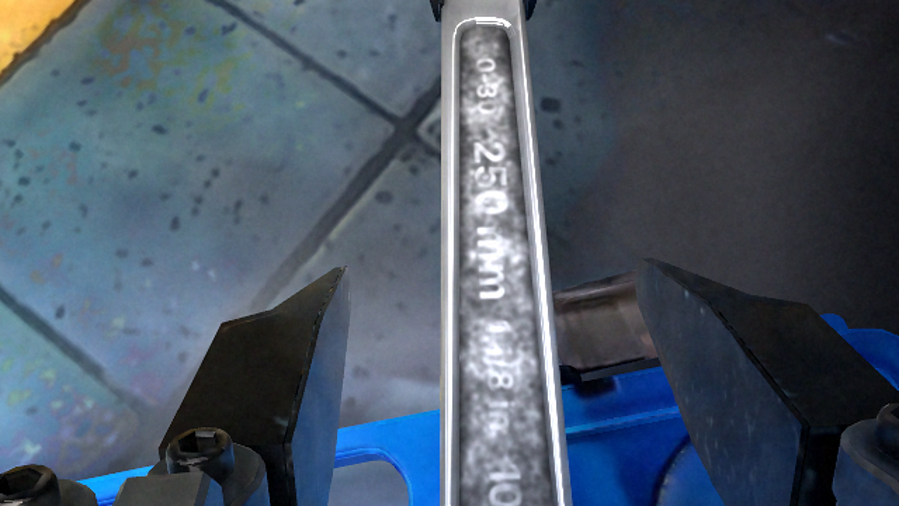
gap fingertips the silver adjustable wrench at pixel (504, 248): 1.7 inches.
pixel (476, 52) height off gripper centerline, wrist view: Up by 1.0 inches.
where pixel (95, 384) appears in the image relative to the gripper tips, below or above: Below.
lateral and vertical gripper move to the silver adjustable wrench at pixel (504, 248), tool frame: Right by 0.2 inches / down by 0.4 inches.
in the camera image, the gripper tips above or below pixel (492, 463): Above.
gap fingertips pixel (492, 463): 1.9 inches.
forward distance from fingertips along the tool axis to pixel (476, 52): 2.8 inches.
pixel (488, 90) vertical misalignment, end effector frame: Up by 0.7 inches.
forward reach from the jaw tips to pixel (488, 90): 2.6 inches.
